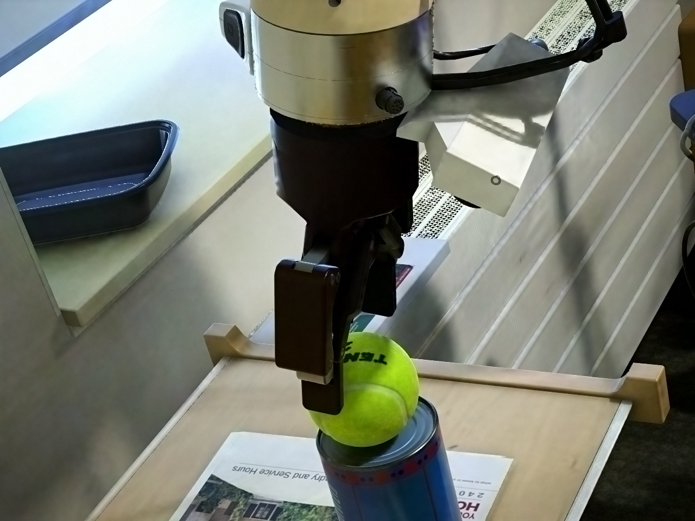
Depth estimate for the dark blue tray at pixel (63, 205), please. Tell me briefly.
1148 millimeters or so.
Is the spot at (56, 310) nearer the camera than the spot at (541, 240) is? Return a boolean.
true
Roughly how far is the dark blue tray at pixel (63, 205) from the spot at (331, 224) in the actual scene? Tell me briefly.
533 millimeters
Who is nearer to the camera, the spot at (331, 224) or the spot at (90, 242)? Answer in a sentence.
The spot at (331, 224) sits closer.
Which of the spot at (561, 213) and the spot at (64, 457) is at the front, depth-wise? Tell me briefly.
Should be the spot at (64, 457).
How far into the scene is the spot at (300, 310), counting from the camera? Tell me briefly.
660 millimeters, roughly.
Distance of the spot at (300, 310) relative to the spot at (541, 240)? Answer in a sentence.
It's about 953 millimeters.
